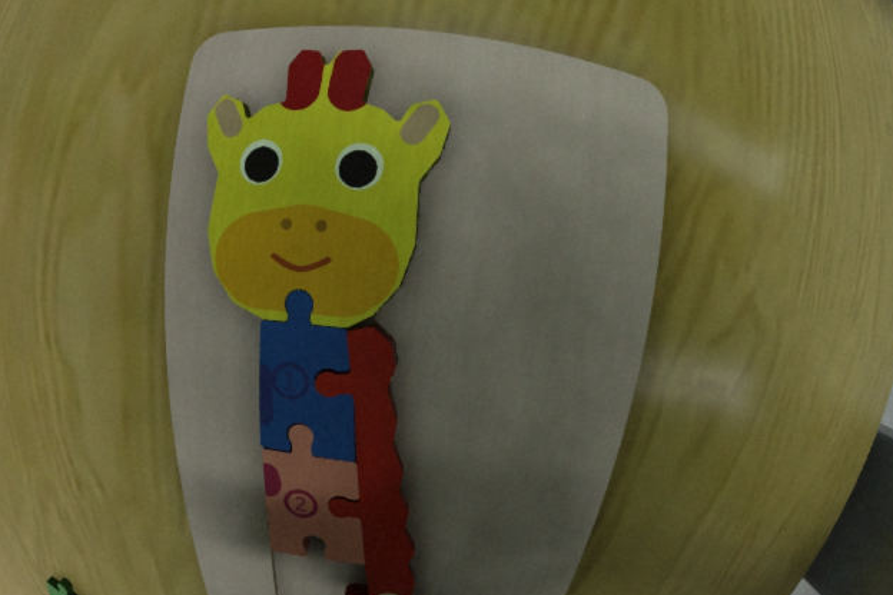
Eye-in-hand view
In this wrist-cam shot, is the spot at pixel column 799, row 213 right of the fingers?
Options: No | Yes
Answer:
Yes
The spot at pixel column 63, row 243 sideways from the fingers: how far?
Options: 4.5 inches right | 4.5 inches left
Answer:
4.5 inches left
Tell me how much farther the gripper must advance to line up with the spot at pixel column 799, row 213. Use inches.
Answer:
0.5 inches
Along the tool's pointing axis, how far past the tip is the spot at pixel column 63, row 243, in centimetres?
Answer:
1.1 centimetres
